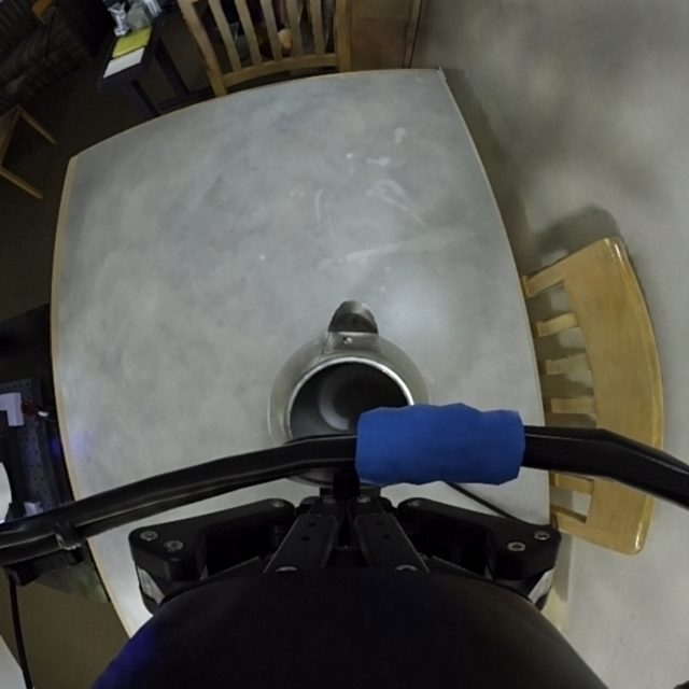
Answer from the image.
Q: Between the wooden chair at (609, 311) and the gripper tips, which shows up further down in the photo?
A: The gripper tips.
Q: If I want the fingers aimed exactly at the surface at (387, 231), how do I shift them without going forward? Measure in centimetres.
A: right 5.8, up 25.2
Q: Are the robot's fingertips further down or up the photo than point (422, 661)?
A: Up.
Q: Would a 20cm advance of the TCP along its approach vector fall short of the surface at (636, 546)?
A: No.
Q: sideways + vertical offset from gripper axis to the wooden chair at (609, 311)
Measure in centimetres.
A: right 33.0, up 13.0
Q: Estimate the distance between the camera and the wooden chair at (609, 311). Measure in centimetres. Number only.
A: 33.5
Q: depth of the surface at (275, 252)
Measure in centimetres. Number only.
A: 44.6
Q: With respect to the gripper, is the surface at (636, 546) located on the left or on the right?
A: right
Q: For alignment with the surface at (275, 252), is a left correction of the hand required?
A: Yes.
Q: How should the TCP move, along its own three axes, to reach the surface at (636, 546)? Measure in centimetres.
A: right 38.0, down 17.8, forward 12.9
